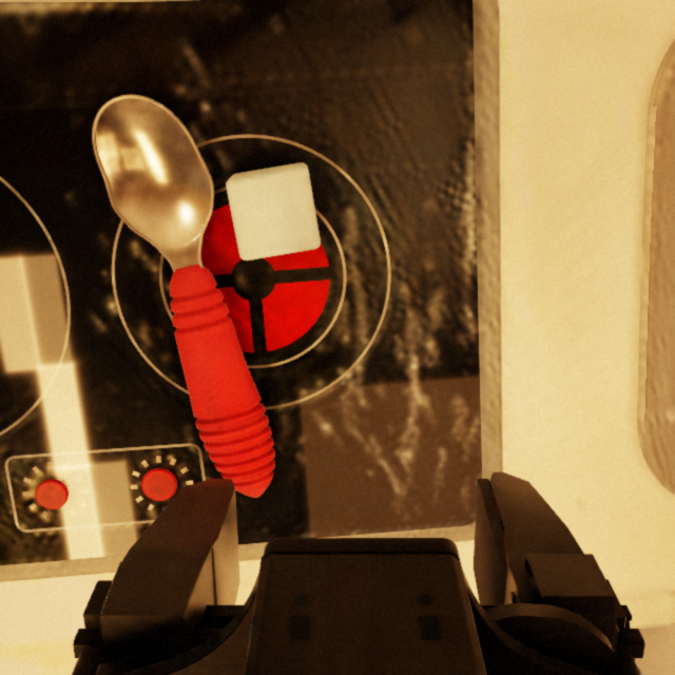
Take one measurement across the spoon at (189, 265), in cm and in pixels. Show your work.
Real size ≈ 13.0 cm
Edges: (124, 95), (271, 479)
Size in the image = sqrt((271 - 124)^2 + (479 - 95)^2) = 411 px
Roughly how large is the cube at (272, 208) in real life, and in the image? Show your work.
Real size ≈ 2.6 cm
Edges: (265, 168), (280, 254)
Size in the image = sqrt((280 - 265)^2 + (254 - 168)^2) = 87 px
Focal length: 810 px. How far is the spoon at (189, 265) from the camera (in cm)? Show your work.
Distance from the camera = focal length * real size / size in the image = 810 * 13.0 / 411 = 25.6 cm
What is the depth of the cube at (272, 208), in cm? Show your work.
Distance from the camera = focal length * real size / size in the image = 810 * 2.6 / 87 = 24.2 cm
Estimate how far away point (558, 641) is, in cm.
12.8
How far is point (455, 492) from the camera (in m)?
0.289
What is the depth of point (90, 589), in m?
0.297
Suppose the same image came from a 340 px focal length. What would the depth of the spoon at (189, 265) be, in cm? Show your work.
Distance from the camera = focal length * real size / size in the image = 340 * 13.0 / 411 = 10.8 cm
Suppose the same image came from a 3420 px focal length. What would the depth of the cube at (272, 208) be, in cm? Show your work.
Distance from the camera = focal length * real size / size in the image = 3420 * 2.6 / 87 = 102.2 cm
